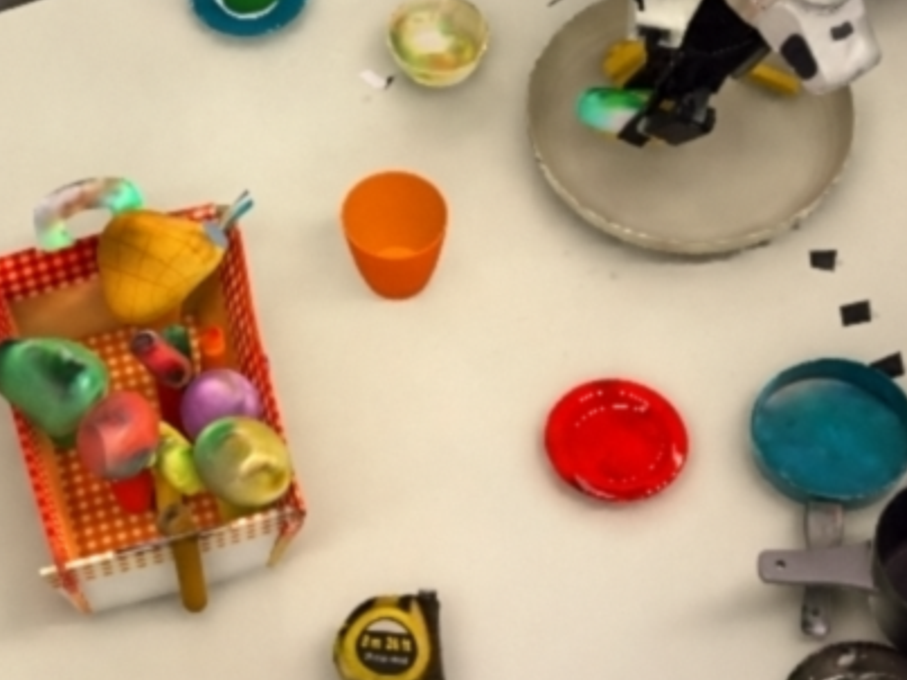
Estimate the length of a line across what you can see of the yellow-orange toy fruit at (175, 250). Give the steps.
True size: about 7.4 cm
Edge pixels: (121, 213), (209, 273)
Size in the image = sqrt((209 - 121)^2 + (273 - 213)^2) = 107 px
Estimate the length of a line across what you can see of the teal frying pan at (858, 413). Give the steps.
True size: about 11.5 cm
Edge pixels: (791, 367), (877, 504)
Size in the image = sqrt((877 - 791)^2 + (504 - 367)^2) = 162 px
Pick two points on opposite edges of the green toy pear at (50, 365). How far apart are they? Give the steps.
True size: about 5.8 cm
Edge pixels: (15, 406), (71, 342)
Size in the image = sqrt((71 - 15)^2 + (406 - 342)^2) = 85 px
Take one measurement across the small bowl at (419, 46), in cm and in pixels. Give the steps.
True size: about 7.9 cm
Edge pixels: (387, 39), (487, 39)
Size in the image = 487 - 387 = 100 px
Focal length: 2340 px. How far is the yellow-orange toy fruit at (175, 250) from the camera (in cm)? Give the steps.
Distance = focal length * true size / size in the image = 2340 * 7.4 / 107 = 161.8 cm
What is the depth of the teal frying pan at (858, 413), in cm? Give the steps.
Distance = focal length * true size / size in the image = 2340 * 11.5 / 162 = 166.1 cm
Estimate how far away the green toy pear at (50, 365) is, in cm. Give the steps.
Distance = focal length * true size / size in the image = 2340 * 5.8 / 85 = 159.7 cm
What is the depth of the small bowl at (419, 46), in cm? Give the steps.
Distance = focal length * true size / size in the image = 2340 * 7.9 / 100 = 184.9 cm
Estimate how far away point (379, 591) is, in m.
1.62
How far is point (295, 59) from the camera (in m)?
1.89
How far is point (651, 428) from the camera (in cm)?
167.0
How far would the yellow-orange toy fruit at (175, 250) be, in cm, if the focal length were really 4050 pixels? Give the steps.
Distance = focal length * true size / size in the image = 4050 * 7.4 / 107 = 280.1 cm
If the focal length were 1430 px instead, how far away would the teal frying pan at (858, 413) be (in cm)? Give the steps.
Distance = focal length * true size / size in the image = 1430 * 11.5 / 162 = 101.5 cm
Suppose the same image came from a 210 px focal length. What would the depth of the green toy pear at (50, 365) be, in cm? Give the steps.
Distance = focal length * true size / size in the image = 210 * 5.8 / 85 = 14.3 cm
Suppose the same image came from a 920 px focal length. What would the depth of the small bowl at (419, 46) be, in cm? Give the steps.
Distance = focal length * true size / size in the image = 920 * 7.9 / 100 = 72.7 cm
